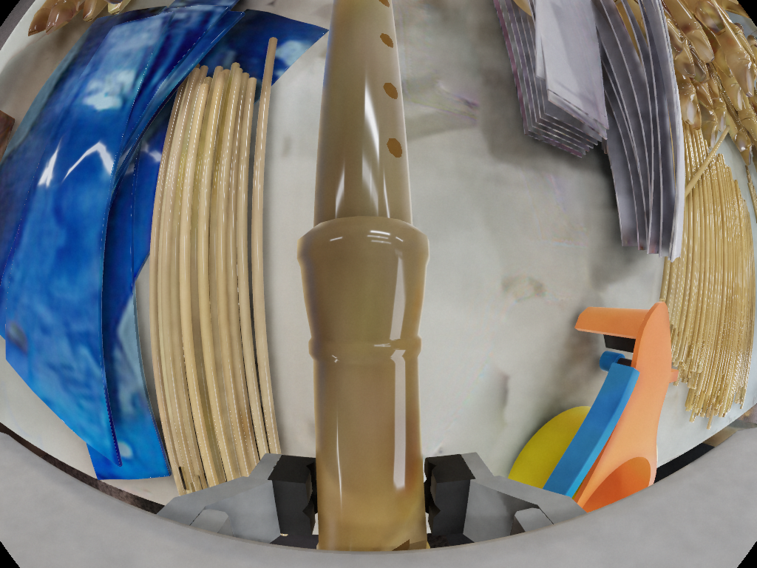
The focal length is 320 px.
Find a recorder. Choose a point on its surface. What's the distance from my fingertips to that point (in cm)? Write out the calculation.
Where the fingertips would meet: pixel (371, 476), depth ~ 8.0 cm
Recorder: pixel (364, 106), depth ~ 6.4 cm
Forward = object depth - fingertip depth = 6.4 - 8.0 = -1.6 cm
Right of the fingertips ~ -0.1 cm
Down from the fingertips ~ -9.6 cm
Total distance = sqrt(forward**2 + right**2 + down**2) = sqrt((-1.6)**2 + (-0.1)**2 + (-9.6)**2) = 9.7 cm
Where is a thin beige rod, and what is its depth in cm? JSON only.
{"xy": [187, 305], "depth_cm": 14.1}
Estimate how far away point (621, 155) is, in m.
0.16
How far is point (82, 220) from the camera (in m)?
0.12
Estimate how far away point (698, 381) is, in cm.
17.4
